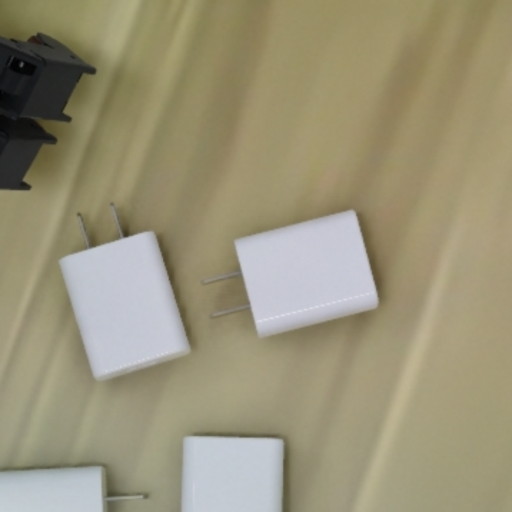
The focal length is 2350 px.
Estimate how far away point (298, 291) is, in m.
0.853
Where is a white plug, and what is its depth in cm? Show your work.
Position in the image: (273, 272)
Edges: (274, 230), (298, 327)
Apparent size = √((298 − 274)² + (327 − 230)²) = 100 px
Actual size ≈ 3.6 cm
Distance from the camera = focal length × actual size / apparent size = 2350 × 3.6 / 100 = 84.6 cm
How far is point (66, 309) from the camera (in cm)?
87.6
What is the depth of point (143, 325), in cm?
85.2
